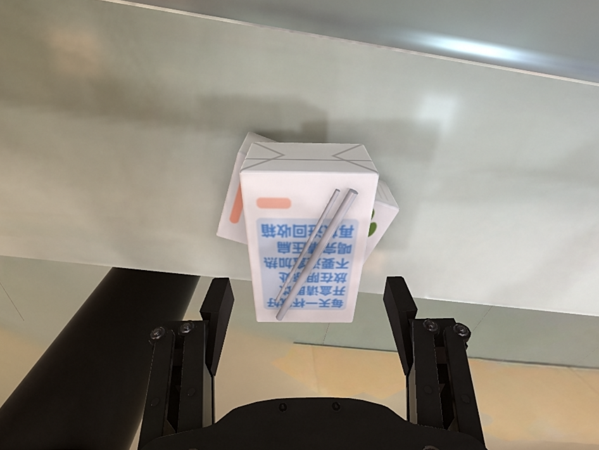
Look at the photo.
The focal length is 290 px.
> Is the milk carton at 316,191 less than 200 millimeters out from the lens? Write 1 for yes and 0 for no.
1
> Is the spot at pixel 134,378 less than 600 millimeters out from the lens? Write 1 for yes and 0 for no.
1
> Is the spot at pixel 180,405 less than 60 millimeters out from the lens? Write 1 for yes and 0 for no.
0
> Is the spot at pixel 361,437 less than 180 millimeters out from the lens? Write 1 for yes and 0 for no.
1
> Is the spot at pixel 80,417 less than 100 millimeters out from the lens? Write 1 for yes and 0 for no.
0
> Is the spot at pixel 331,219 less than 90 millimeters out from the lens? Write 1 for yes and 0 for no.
0
